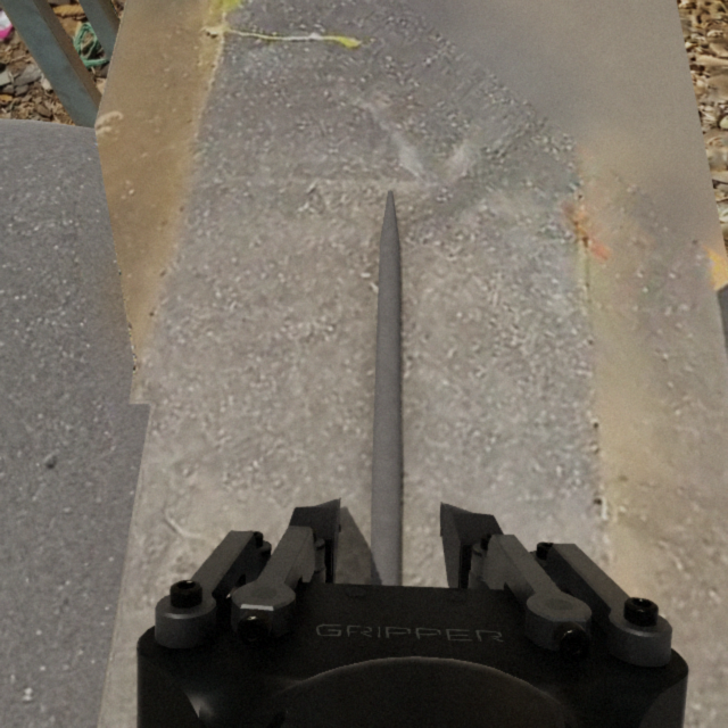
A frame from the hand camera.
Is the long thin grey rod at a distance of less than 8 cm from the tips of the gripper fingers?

Yes

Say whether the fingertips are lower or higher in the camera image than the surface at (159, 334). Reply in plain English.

The fingertips are lower in the camera image.

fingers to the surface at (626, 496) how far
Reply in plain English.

Measured at the fingertips, my distance to the surface at (626, 496) is 8.3 cm.

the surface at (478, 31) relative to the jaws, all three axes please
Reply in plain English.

In gripper coordinates, the offset from the fingertips to the surface at (478, 31) is 4.6 cm to the right, 20.0 cm up and 11.9 cm forward.

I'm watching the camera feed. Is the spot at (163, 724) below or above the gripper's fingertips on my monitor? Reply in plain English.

The spot at (163, 724) appears below the gripper's fingertips in the photo.

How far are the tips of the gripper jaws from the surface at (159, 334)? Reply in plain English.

The surface at (159, 334) lies roughly 11.0 cm from the fingertips.

